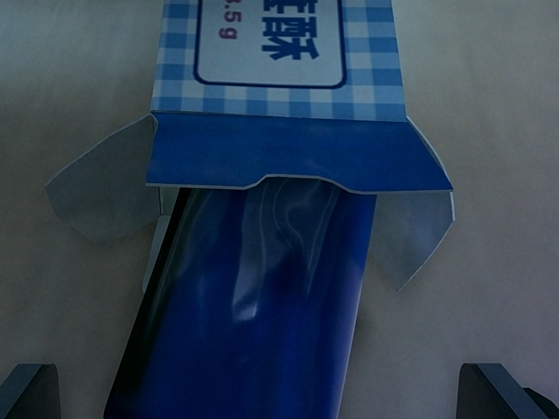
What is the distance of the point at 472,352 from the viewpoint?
166mm

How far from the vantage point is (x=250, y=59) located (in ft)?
0.442

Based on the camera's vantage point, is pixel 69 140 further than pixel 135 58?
No

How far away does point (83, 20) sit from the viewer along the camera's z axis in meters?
0.261

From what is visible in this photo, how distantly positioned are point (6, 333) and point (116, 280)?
1.26 inches

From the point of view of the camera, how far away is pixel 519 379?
6.35 inches

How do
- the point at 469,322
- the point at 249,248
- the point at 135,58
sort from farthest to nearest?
1. the point at 135,58
2. the point at 469,322
3. the point at 249,248

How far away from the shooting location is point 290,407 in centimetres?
11.0

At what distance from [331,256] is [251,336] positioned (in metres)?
0.024

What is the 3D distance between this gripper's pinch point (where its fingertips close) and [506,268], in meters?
0.090

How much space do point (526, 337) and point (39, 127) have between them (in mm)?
170

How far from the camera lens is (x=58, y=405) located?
12.6 centimetres

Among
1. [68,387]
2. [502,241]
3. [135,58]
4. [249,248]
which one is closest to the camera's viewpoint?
[249,248]

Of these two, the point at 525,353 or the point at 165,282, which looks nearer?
the point at 165,282

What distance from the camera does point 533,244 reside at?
0.630 ft

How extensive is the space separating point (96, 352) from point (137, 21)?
0.158 m

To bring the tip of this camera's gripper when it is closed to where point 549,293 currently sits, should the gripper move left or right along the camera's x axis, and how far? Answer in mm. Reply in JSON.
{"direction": "right", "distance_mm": 81}

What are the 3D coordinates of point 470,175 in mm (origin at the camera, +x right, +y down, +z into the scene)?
(64, -11, 211)

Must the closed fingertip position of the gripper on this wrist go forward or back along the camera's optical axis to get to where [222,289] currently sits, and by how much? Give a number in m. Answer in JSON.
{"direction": "back", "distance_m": 0.020}

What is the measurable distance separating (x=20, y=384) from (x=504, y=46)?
0.231 m

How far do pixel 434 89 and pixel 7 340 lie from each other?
175 mm

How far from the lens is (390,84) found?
0.437 feet

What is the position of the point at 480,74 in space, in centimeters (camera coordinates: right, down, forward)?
(8.0, -5.4, 25.0)

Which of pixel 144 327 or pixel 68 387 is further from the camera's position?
pixel 68 387

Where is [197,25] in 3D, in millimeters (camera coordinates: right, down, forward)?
(-19, -41, 138)

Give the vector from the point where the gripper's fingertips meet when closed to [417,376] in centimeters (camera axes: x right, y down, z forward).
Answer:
(4.0, 0.3, 2.5)

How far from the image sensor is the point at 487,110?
23.4 centimetres
